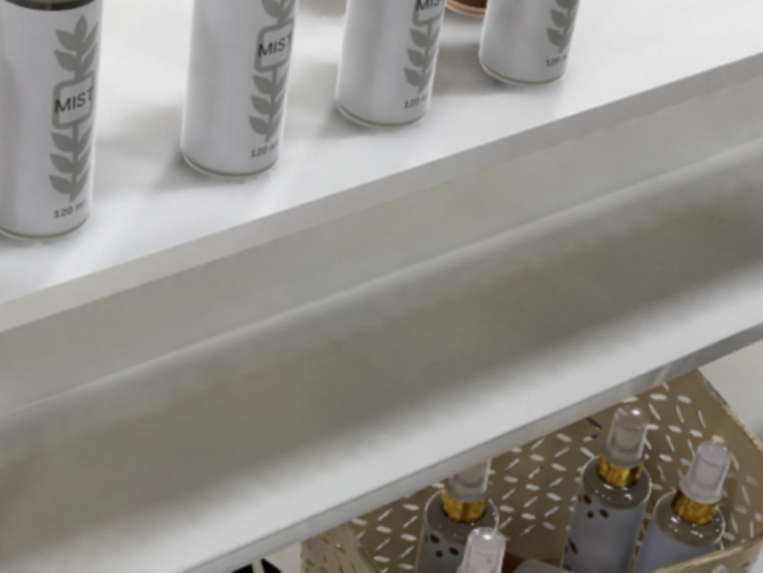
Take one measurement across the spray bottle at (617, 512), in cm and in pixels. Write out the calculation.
Physical size ≈ 4.2 cm
Endpoints: (574, 502), (642, 518)
Size in pixels = √((642 - 574)² + (518 - 502)²) = 70 px
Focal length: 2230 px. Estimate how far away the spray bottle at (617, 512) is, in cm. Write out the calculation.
Distance from the camera = focal length × physical size / size in pixels = 2230 × 4.2 / 70 = 133.8 cm
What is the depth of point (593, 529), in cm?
131.8
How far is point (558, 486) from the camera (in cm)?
139.2
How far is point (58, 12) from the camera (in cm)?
81.3
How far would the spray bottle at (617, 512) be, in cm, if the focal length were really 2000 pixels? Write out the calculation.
Distance from the camera = focal length × physical size / size in pixels = 2000 × 4.2 / 70 = 120.0 cm
